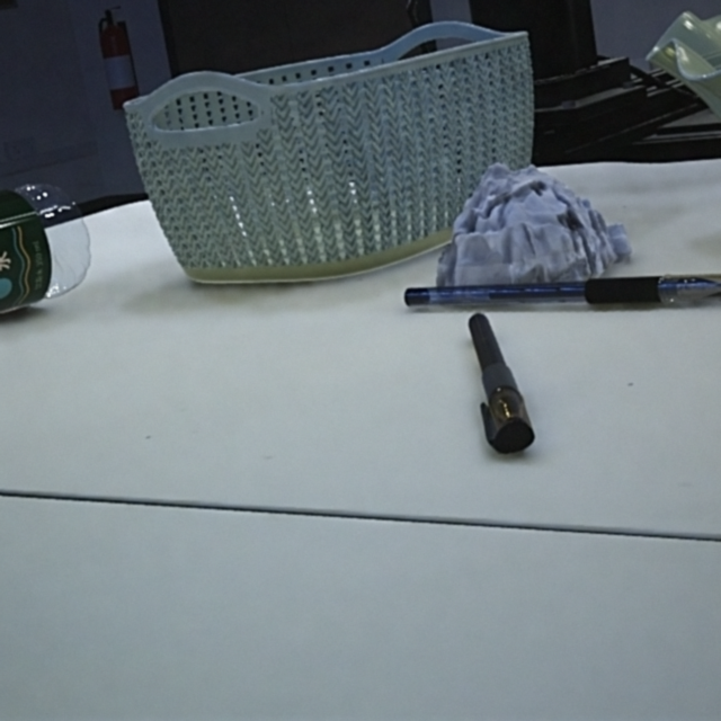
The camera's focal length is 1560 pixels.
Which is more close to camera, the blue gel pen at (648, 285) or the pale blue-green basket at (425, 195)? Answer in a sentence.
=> It's the blue gel pen.
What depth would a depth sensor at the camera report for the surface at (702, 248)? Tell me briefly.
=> 26.4 in, roughly.
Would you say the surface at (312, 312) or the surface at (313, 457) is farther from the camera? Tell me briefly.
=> The surface at (312, 312).
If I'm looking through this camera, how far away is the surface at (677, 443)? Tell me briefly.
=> About 16.4 in from the camera.
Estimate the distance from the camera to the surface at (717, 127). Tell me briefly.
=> Depth: 45.6 in.
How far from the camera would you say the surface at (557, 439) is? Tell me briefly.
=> 17.2 in or so.
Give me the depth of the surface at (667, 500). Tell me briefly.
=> Roughly 14.8 in from the viewpoint.
